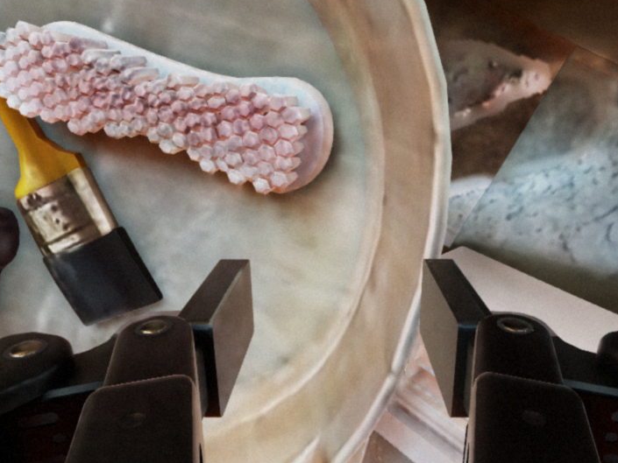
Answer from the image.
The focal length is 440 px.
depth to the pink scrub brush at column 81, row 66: 22.1 cm
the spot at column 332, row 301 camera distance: 26.4 cm
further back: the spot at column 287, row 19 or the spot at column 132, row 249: the spot at column 132, row 249
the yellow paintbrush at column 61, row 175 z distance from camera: 26.6 cm
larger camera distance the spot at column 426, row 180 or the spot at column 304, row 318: the spot at column 304, row 318
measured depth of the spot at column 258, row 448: 24.9 cm
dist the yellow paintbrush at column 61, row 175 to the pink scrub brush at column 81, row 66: 7.3 cm
